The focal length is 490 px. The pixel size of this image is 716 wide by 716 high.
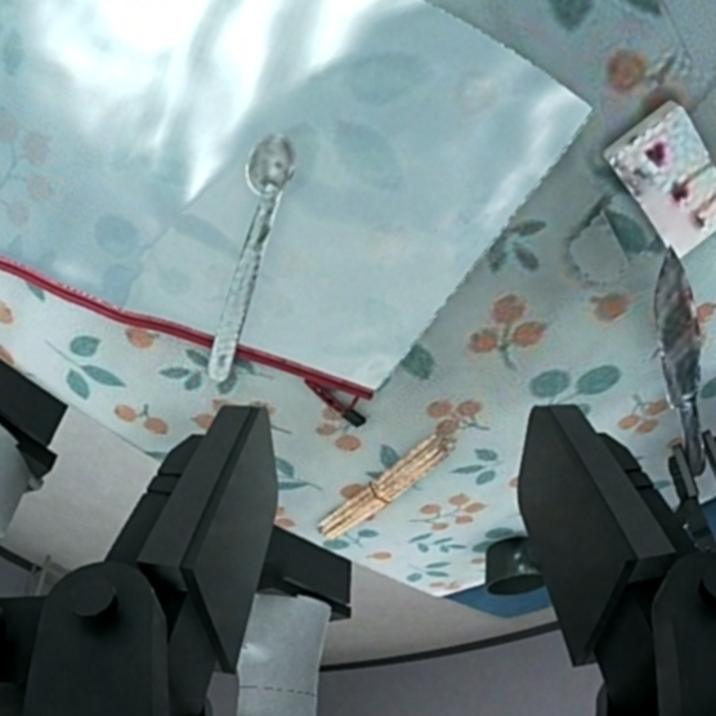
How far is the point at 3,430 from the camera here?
1.280 ft

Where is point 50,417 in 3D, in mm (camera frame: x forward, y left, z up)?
(443, 322, -63)

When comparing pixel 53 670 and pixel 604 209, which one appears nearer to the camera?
pixel 53 670

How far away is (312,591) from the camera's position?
66.1cm

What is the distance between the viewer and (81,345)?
0.326 meters

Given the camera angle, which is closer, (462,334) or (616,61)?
(616,61)

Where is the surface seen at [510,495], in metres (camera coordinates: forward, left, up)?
(0.445, -0.146, -0.133)

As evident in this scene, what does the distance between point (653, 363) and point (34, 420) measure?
1.847 feet

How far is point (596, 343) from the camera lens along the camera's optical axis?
30.6 cm

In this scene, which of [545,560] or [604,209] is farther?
[604,209]

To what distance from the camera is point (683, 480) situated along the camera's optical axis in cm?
26.1

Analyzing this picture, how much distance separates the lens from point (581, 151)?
21.6cm

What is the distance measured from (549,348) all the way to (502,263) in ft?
0.259

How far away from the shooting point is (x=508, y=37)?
180 mm

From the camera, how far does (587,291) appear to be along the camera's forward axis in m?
0.277

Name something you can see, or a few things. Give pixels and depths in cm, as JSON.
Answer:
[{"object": "long-handled spoon", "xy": [269, 171], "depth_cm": 22.7}, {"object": "zip bag", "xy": [151, 205], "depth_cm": 24.3}, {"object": "knife", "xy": [687, 375], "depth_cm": 22.0}]

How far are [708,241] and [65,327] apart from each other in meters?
0.439

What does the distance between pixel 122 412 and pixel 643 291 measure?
1.321ft
